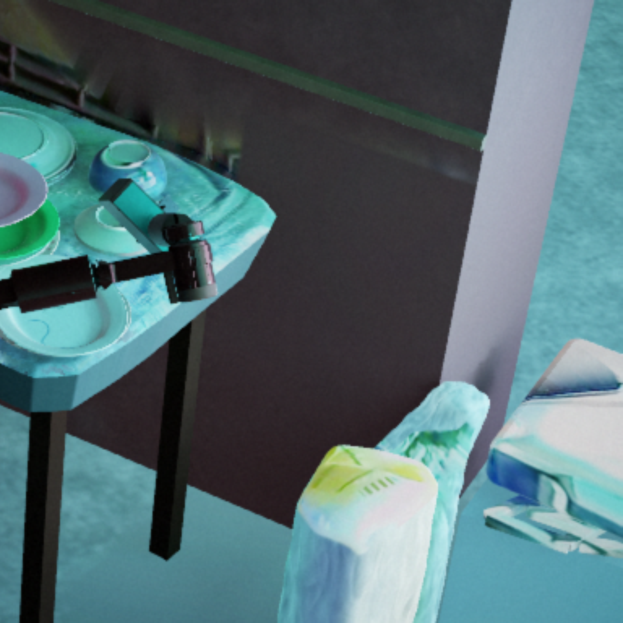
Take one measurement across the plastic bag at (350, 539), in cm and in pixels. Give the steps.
Real size ≈ 22.8 cm
Opposite edges: (293, 530), (427, 551)
Apparent size = sqrt((427 - 293)^2 + (551 - 530)^2) = 136 px
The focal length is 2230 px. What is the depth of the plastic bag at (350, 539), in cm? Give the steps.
Distance from the camera = focal length * real size / apparent size = 2230 * 22.8 / 136 = 373.9 cm
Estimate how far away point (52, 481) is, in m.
3.46
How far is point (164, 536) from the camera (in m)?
3.92
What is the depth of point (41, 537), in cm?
351.4
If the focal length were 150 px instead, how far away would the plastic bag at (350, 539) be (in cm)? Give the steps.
Distance from the camera = focal length * real size / apparent size = 150 * 22.8 / 136 = 25.1 cm
